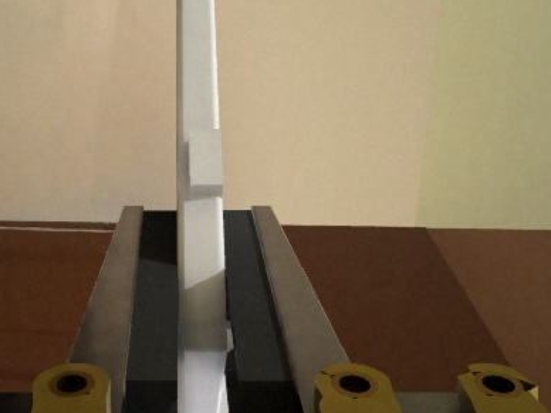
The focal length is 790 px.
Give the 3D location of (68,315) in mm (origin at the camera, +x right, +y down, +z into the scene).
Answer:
(-312, 166, 1168)

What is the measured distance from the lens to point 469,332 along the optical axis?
1.196 meters

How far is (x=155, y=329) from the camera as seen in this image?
12.4 centimetres

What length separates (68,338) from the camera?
3.646 ft

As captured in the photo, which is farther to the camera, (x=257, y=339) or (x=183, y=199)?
(x=183, y=199)

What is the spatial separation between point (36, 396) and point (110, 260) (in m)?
0.051

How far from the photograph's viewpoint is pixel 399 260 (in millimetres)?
1404

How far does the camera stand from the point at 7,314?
3.808 ft

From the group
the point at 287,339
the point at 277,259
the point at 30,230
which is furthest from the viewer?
the point at 30,230

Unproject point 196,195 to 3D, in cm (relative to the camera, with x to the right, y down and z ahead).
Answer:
(-1.6, -0.2, 15.5)

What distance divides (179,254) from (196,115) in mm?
34

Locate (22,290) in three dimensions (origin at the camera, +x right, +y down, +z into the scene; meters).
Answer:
(-0.407, 0.136, 1.230)

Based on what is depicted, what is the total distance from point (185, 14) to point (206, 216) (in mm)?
57

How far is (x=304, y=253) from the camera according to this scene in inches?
55.51

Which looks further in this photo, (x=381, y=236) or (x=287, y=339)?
(x=381, y=236)

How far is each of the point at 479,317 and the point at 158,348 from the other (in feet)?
3.854

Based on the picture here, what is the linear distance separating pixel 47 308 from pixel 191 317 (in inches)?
43.46

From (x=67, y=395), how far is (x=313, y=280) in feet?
4.032

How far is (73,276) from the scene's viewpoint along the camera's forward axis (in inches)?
50.55

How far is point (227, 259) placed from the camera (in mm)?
150

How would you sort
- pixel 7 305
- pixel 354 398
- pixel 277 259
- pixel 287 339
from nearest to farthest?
pixel 354 398
pixel 287 339
pixel 277 259
pixel 7 305

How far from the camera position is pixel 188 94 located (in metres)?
0.170

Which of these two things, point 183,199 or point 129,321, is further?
point 183,199
